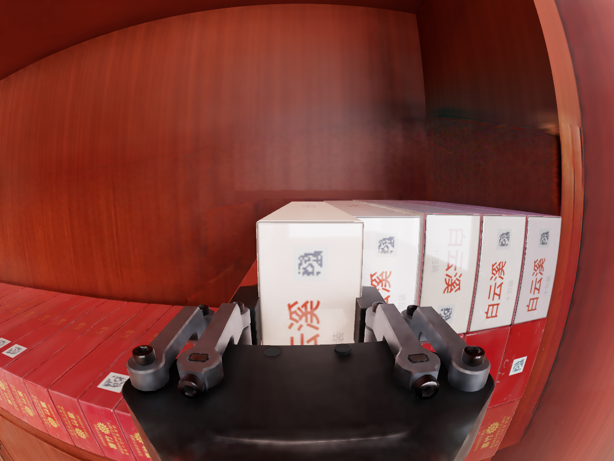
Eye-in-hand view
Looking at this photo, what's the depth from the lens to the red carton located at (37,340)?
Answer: Looks like 28.1 cm.
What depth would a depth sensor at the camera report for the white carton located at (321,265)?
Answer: It's about 12.3 cm away.
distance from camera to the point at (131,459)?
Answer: Around 21.1 cm.
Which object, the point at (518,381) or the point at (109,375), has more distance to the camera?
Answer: The more distant is the point at (109,375).
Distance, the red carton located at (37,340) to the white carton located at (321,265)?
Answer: About 45.4 cm apart.
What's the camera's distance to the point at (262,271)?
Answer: Approximately 12.3 cm.
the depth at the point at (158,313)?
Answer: It's 43.7 cm away.
